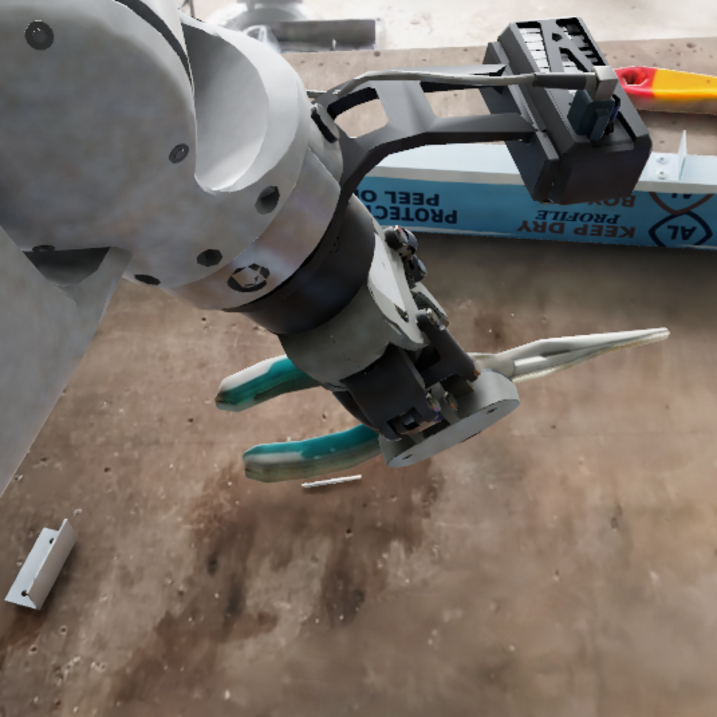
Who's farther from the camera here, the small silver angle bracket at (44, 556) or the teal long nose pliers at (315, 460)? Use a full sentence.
Between the small silver angle bracket at (44, 556) and the teal long nose pliers at (315, 460), the greater distance from the camera belongs to the small silver angle bracket.
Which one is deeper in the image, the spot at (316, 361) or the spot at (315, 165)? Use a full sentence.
Of the spot at (315, 165) and the spot at (316, 361), the more remote from the camera is the spot at (316, 361).
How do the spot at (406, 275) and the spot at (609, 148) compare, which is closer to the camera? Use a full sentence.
In the depth comparison of the spot at (406, 275) and the spot at (609, 148), the closer one is the spot at (609, 148).
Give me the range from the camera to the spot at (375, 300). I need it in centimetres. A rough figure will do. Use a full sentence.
The z-distance from the camera to the spot at (375, 300) is 34 cm.
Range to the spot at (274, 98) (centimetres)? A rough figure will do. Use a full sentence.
The photo places the spot at (274, 98) at a depth of 29 cm.
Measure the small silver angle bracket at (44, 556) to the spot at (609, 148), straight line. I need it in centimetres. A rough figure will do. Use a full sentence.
The Euclidean distance from the small silver angle bracket at (44, 556) to the spot at (609, 148) measures 33 cm.
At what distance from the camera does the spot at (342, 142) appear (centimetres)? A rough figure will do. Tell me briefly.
The spot at (342, 142) is at a depth of 33 cm.
